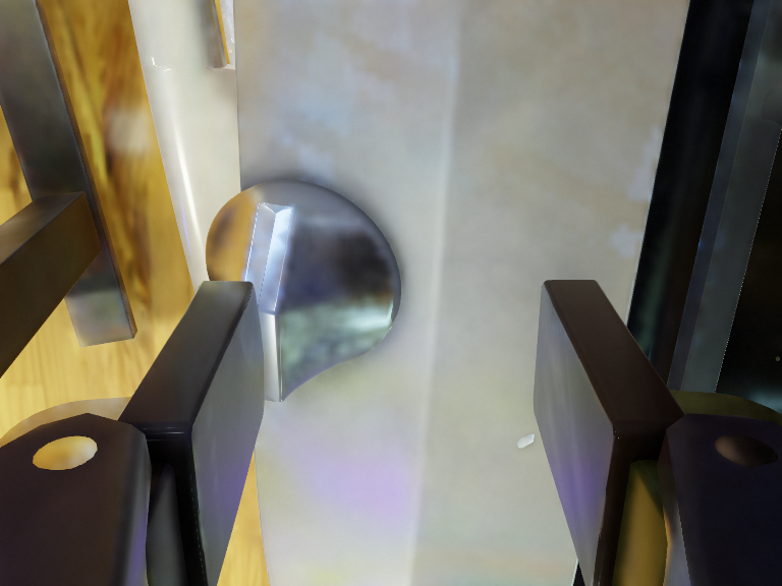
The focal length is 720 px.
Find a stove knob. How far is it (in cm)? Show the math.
Position in the image: (321, 325)
Opposite edges: (262, 183), (346, 363)
Size in pixels = √((346 - 262)² + (363 - 183)²) = 199 px
Physical size ≈ 4.8 cm
Distance = focal length · physical size / size in pixels = 720 · 4.8 / 199 = 17.4 cm
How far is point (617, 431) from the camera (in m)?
0.06
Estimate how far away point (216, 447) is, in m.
0.07
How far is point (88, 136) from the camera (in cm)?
101.8
